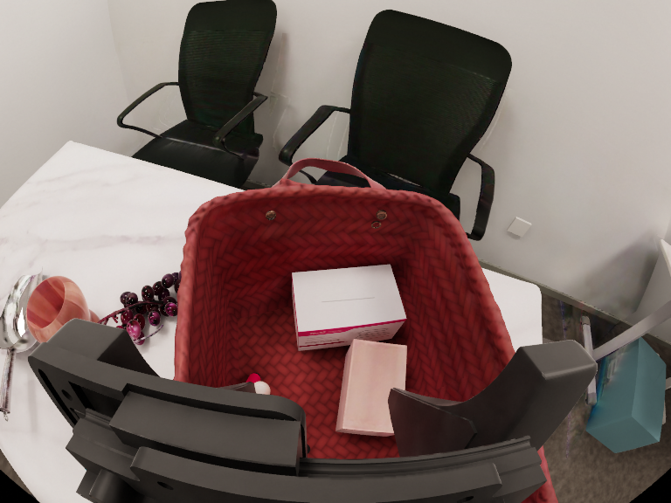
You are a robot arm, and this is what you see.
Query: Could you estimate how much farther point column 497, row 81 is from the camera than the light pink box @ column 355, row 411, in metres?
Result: 0.431
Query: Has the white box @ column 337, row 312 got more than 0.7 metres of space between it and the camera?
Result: no
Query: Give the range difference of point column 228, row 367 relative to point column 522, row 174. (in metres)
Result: -0.655
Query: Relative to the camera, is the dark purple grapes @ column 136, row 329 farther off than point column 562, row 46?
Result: no
